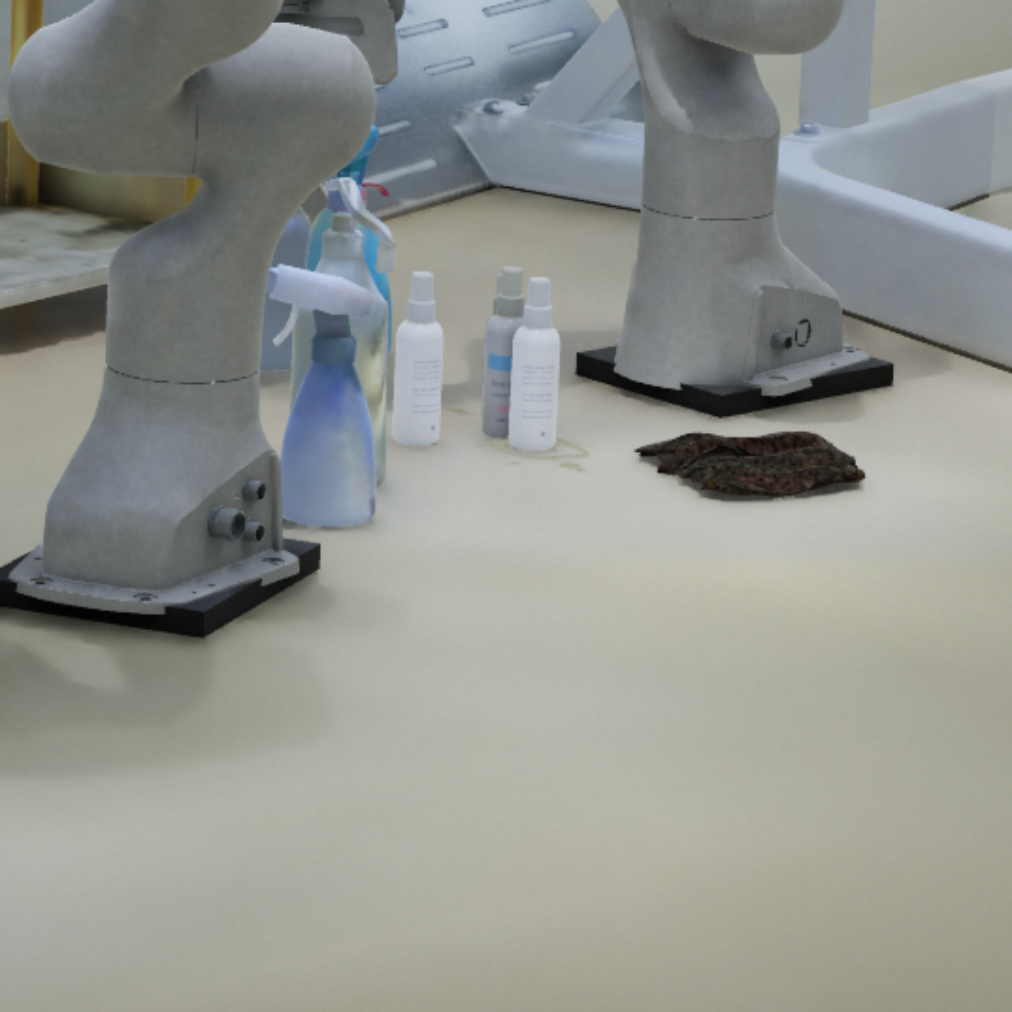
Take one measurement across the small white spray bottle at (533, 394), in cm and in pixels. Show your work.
Actual span ≈ 9.7 cm
Endpoints: (531, 450), (537, 327)
Span in the image = √((537 - 531)² + (450 - 327)²) = 123 px
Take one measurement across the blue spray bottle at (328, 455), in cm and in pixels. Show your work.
Actual span ≈ 12.0 cm
Endpoints: (328, 363), (328, 525)
Span in the image = 525 - 363 = 162 px
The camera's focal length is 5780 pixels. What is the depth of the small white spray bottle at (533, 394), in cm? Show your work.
Distance from the camera = focal length × actual span / span in the image = 5780 × 9.7 / 123 = 455.8 cm
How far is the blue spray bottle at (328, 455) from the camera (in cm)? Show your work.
Distance from the camera = focal length × actual span / span in the image = 5780 × 12.0 / 162 = 428.1 cm
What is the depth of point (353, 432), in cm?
428.1
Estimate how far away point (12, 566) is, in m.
4.062
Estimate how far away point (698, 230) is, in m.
4.682
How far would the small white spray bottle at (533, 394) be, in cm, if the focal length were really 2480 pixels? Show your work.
Distance from the camera = focal length × actual span / span in the image = 2480 × 9.7 / 123 = 195.6 cm
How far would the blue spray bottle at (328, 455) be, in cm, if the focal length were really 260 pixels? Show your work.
Distance from the camera = focal length × actual span / span in the image = 260 × 12.0 / 162 = 19.3 cm
